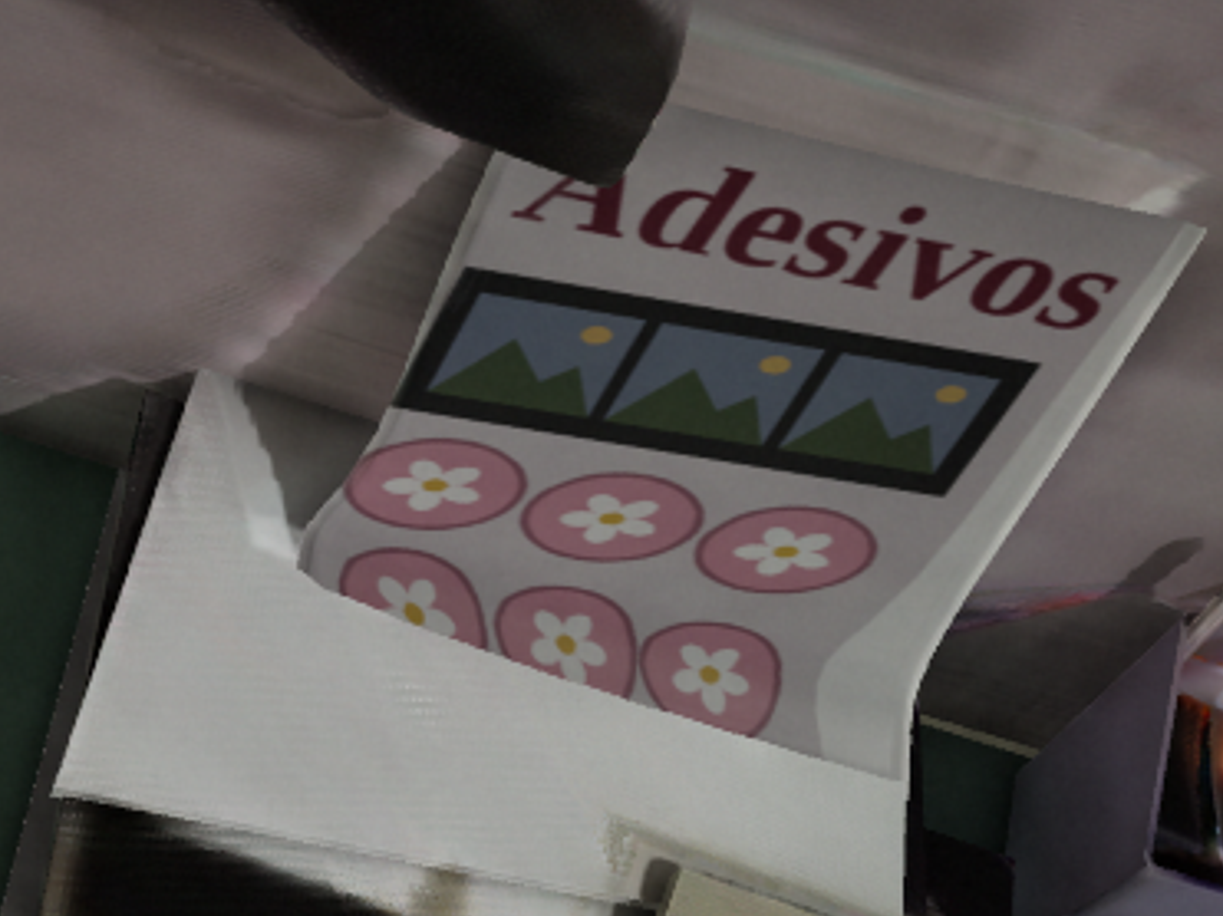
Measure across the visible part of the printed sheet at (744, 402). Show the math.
Actual size ≈ 15.1 cm
Opposite edges: (435, 290), (1028, 506)
Apparent size = sqrt((1028 - 435)^2 + (506 - 290)^2) = 631 px
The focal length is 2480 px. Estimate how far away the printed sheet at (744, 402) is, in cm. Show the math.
Depth = focal length * actual size / apparent size = 2480 * 15.1 / 631 = 59.3 cm
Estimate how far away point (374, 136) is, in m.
0.565
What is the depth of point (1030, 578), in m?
0.673
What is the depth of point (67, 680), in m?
0.693
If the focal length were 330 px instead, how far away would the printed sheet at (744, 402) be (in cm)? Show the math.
Depth = focal length * actual size / apparent size = 330 * 15.1 / 631 = 7.9 cm
